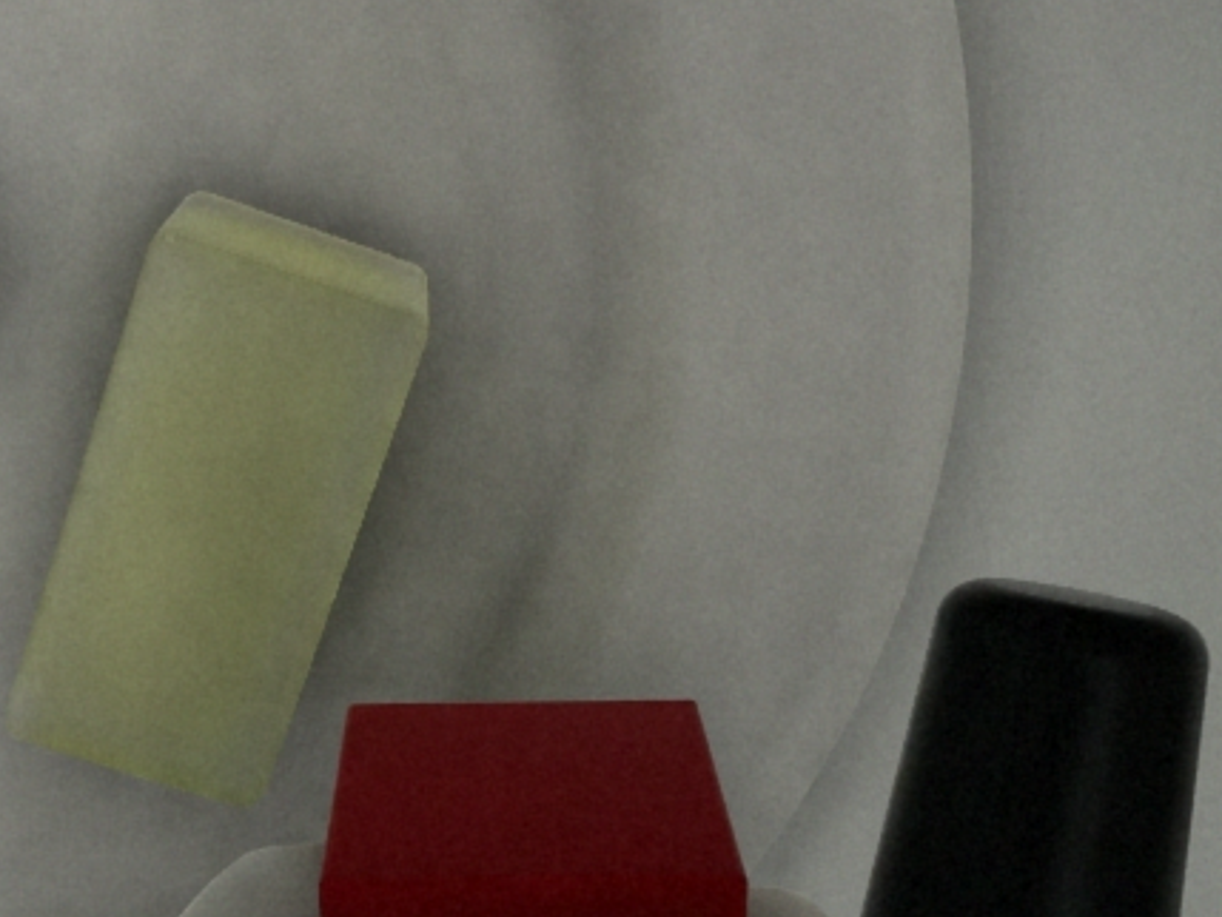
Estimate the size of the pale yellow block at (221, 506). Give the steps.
Real span: about 4.2 cm
Opposite edges: (138, 777), (307, 227)
Apparent span = sqrt((307 - 138)^2 + (777 - 227)^2) = 575 px
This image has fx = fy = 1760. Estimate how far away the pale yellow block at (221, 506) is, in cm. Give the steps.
Distance from the camera = focal length * real span / apparent span = 1760 * 4.2 / 575 = 12.9 cm
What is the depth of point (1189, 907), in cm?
16.0
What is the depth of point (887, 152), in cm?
12.7
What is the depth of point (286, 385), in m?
0.121
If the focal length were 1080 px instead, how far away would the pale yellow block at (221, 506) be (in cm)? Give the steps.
Distance from the camera = focal length * real span / apparent span = 1080 * 4.2 / 575 = 7.9 cm
